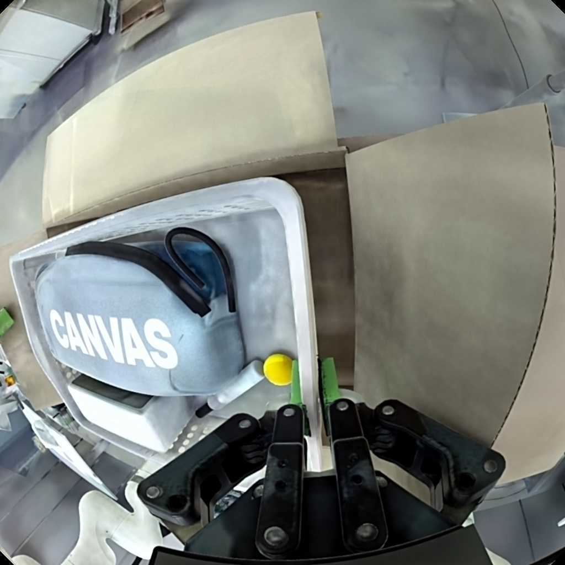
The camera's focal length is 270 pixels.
Tell me which of the small yellow ovoid at (282, 366) and the point at (228, 410) is more distant from the lens. Answer: point at (228, 410)
Which has the larger distance to the camera, the point at (448, 273) or the blue-grey canvas pouch at (163, 324)? Answer: blue-grey canvas pouch at (163, 324)
Tell me the distance from the viewpoint to the point at (124, 189). [inches] Leave out the unit. Answer: 7.2
